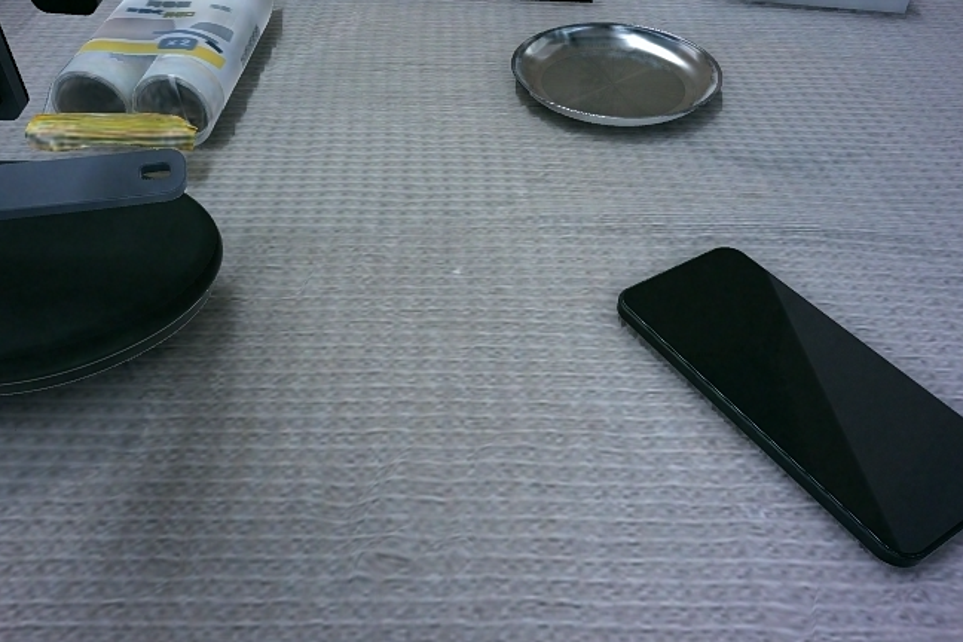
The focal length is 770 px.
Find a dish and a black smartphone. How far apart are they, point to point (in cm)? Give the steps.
Dish: at (595, 88), depth ≈ 51.1 cm
Black smartphone: at (858, 418), depth ≈ 30.2 cm
Gap across the image ≈ 20.3 cm
Depth gap = 51.1 - 30.2 = 20.9 cm
Straight-line distance = sqrt(gap across the image^2 + depth gap^2) = sqrt(20.3^2 + 20.9^2) = 29.1 cm
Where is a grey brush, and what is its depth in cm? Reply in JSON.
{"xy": [5, 185], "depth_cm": 28.3}
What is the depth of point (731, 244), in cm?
39.4
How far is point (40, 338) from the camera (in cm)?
28.9
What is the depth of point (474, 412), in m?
0.316
